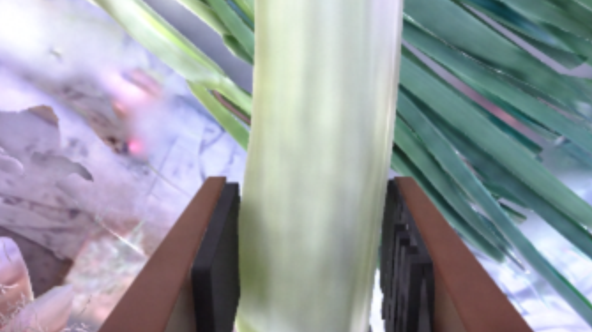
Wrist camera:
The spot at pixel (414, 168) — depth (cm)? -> 37.3
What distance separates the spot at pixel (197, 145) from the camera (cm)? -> 44.0
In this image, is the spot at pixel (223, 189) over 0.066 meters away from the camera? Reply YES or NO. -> YES
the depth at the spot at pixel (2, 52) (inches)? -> 16.0
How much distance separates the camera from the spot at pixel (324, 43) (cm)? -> 8.0
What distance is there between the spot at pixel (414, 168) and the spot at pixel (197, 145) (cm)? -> 19.7
